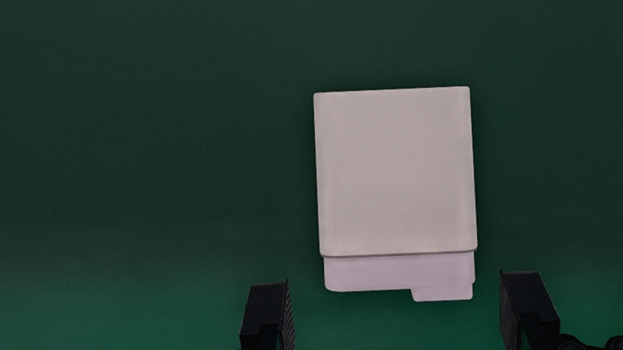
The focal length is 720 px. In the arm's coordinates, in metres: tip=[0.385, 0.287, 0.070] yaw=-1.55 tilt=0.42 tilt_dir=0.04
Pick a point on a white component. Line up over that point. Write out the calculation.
White component: at (413, 212)
Going straight down, the gripper lands at: (393, 289)
Error right in the image ~ 0.005 m
Error up in the image ~ 0.019 m
Image right, in the arm's axes = (cos(yaw), sin(yaw)) = (cos(-1.55), sin(-1.55)) = (0.021, -1.000)
Image up, in the arm's axes = (-sin(yaw), cos(yaw)) = (1.000, 0.021)
Move = error right * image right + error up * image up = 0.005 * (0.021, -1.000) + 0.019 * (1.000, 0.021) = (0.019, -0.005) m
Target = tip + move = (0.385, 0.287) + (0.019, -0.005) = (0.404, 0.282) m
Length of the move = sqrt(0.019**2 + (-0.005)**2) = 0.01965 m
Lined up already (within 0.02 m)? 0.01965 < 0.02, so yes
